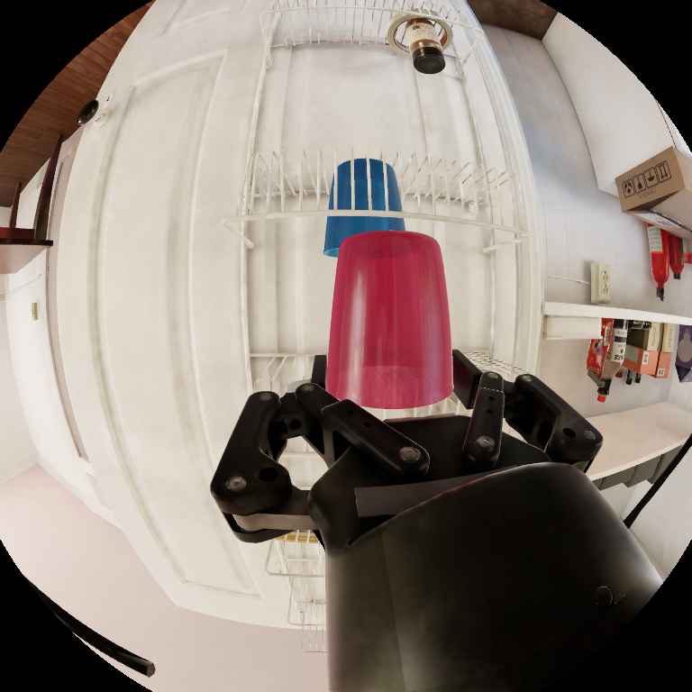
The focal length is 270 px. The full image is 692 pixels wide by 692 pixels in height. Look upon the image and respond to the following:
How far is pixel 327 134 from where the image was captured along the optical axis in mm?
282

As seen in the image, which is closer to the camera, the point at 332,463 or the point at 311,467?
the point at 332,463

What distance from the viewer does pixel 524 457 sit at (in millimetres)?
72

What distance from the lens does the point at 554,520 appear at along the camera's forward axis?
27 mm

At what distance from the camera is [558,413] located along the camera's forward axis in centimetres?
8.7

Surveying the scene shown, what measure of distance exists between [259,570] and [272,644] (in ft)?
2.97

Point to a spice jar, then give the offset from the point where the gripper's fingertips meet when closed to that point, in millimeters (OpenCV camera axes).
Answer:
(414, 46), offset (64, -404, 20)

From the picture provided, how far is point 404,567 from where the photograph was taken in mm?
32

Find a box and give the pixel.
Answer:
(645, 358)

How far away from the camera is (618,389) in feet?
2.05

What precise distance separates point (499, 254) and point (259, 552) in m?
0.63

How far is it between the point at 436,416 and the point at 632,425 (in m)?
1.06

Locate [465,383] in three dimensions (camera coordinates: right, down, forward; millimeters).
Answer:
(65, 20, 138)

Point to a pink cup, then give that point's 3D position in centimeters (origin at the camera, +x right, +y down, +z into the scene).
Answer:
[371,359], at (1.2, 0.6, 12.5)

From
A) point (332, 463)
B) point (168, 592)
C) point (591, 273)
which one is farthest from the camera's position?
point (591, 273)

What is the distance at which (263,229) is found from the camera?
298 millimetres

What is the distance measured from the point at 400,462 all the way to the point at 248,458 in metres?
0.05

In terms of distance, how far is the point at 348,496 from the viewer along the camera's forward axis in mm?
66

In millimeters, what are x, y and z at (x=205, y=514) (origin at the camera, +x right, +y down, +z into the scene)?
(-244, 292, 369)

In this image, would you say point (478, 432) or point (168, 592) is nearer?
point (478, 432)
